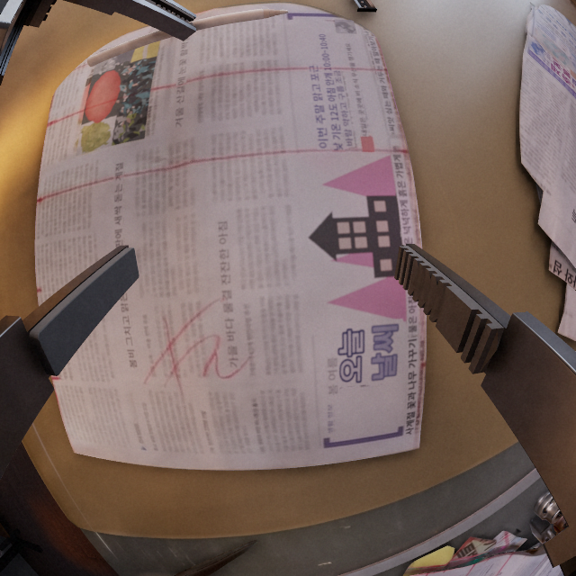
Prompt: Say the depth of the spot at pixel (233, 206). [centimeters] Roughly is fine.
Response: ~19 centimeters

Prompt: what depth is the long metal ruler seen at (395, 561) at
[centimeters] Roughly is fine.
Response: ~21 centimeters

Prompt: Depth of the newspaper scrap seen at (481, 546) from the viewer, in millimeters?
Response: ~210 millimeters

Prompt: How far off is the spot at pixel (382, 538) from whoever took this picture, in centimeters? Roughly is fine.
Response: ~21 centimeters

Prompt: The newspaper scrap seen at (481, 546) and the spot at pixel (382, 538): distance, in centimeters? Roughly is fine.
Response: ~17 centimeters

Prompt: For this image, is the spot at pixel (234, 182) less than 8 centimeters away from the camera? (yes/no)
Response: no

